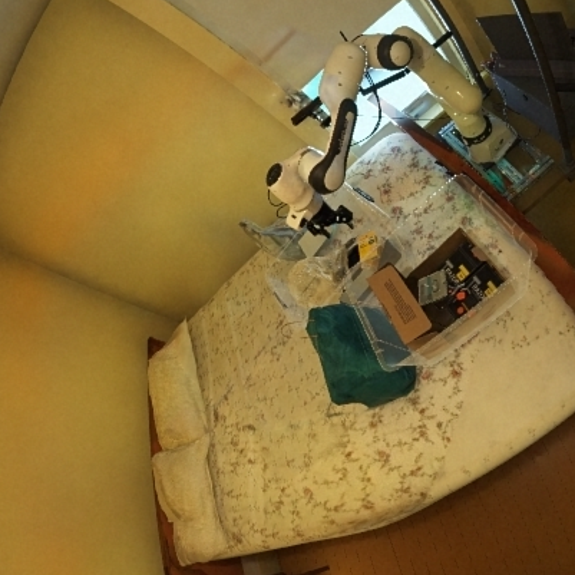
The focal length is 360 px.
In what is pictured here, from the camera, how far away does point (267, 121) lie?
1721mm

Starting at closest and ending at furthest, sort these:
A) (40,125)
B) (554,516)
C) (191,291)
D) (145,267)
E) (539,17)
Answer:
(539,17), (554,516), (40,125), (145,267), (191,291)

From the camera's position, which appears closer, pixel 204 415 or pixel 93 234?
pixel 204 415

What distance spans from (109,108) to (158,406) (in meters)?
1.656

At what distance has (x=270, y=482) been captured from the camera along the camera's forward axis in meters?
1.395

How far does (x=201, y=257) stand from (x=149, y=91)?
121.0 cm

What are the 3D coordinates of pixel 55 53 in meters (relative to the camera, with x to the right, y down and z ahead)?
(-1.085, -1.079, 1.156)

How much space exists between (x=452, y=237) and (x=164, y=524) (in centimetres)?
205.4

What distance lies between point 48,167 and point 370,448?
2.100 m

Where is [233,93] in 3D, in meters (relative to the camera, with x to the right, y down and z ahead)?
(-0.264, -0.953, 1.564)

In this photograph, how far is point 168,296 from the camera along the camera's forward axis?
2.658 m

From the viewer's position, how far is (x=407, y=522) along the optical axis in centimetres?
158.6

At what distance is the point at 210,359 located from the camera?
80.63 inches

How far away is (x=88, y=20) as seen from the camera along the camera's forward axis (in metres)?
1.091

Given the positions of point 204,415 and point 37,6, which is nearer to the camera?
point 37,6

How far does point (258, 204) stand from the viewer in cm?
214.7

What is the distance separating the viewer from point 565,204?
153.6cm

